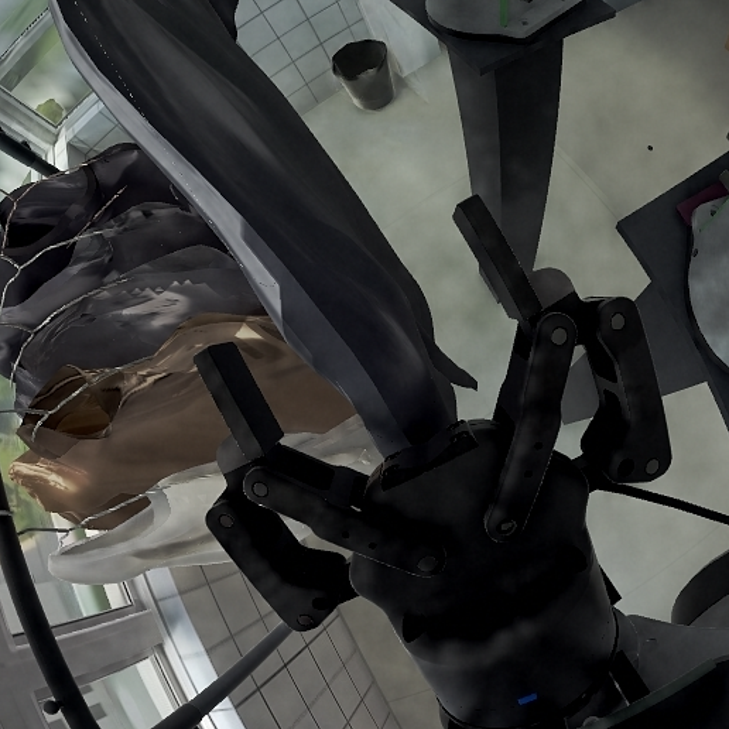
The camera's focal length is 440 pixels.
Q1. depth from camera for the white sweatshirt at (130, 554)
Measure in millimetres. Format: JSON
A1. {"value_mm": 498}

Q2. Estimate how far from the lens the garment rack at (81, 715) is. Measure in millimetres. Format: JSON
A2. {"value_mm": 206}

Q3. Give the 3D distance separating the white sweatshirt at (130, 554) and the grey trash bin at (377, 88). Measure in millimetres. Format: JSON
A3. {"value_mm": 1859}

